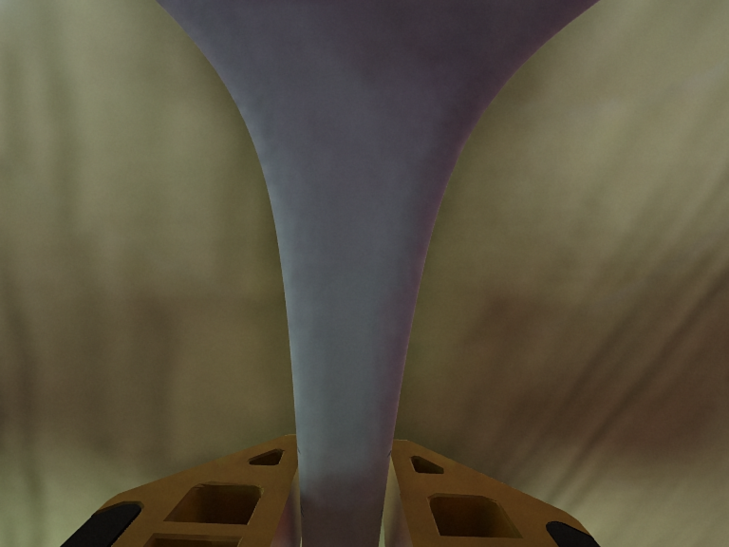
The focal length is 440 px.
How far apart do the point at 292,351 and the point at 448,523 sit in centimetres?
4.5

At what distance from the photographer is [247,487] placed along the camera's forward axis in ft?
0.227

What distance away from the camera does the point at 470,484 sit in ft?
0.237

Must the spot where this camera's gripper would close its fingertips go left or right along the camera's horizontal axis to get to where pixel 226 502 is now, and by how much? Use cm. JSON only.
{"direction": "left", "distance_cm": 1.8}

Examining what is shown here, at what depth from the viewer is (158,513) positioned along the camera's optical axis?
6.1cm

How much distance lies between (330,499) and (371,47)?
0.061 metres

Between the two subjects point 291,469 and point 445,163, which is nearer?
point 445,163

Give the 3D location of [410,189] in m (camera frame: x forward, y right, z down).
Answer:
(0.037, 0.004, -0.007)

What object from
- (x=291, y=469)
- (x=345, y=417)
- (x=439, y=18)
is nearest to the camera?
(x=439, y=18)

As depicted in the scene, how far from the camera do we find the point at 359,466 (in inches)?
2.38

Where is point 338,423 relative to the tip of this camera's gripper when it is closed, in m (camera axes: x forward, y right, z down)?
(-0.038, 0.001, -0.020)

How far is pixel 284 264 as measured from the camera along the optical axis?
0.042m

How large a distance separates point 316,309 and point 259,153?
0.016m

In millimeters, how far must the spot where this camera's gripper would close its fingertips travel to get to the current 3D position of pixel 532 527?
41

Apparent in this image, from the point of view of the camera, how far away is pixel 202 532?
0.057 metres

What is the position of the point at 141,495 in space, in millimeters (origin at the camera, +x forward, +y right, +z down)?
(65, -33, 33)

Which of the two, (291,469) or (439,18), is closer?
(439,18)

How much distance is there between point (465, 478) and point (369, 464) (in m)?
0.023

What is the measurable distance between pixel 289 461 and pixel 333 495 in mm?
15

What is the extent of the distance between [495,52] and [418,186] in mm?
11

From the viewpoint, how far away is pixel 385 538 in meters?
0.086

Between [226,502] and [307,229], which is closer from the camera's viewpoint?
[307,229]

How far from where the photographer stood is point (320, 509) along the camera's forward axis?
68 mm

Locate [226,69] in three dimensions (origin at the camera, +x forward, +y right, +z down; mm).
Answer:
(32, -10, -15)

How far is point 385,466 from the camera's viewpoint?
0.207 feet

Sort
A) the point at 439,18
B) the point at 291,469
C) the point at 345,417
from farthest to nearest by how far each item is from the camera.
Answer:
the point at 291,469 → the point at 345,417 → the point at 439,18
